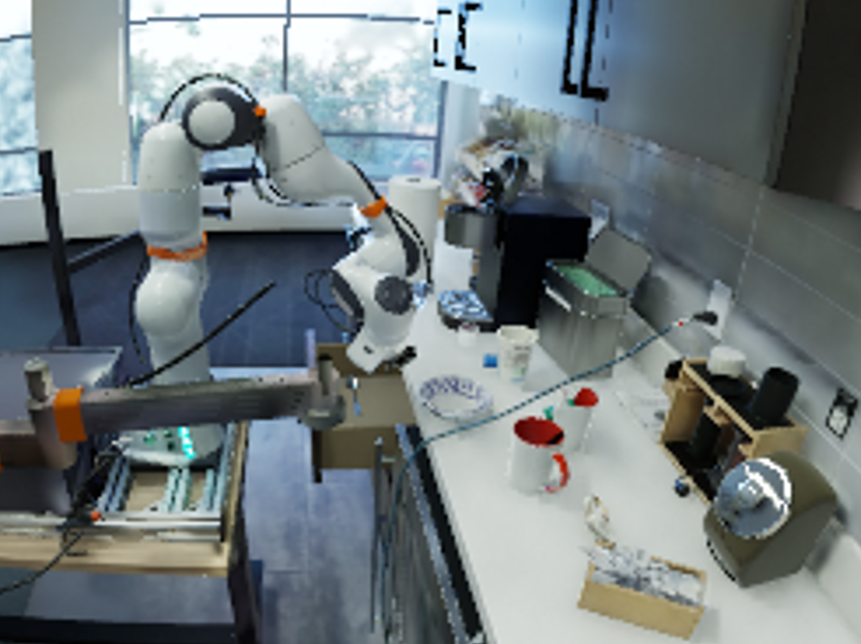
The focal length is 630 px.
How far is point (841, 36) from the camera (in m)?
0.513
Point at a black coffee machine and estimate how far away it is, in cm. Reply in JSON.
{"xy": [523, 246], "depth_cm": 150.5}
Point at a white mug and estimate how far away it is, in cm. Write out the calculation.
Location: (530, 481)
Edge pixels: (539, 416), (539, 492)
Span in the image = 492 - 416 = 76 px
Physical span ≈ 13.2 cm
Depth = focal length × physical span / span in the image = 630 × 13.2 / 76 = 109.4 cm
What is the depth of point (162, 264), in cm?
104.0
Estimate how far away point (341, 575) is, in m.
2.010
